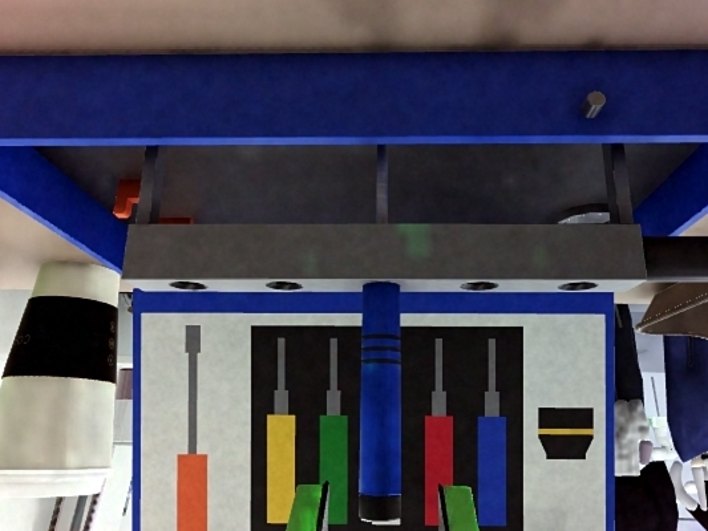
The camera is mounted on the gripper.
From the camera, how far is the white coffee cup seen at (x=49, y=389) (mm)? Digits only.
411
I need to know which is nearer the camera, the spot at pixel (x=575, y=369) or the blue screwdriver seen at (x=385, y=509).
blue screwdriver seen at (x=385, y=509)
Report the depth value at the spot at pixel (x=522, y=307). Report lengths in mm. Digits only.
356
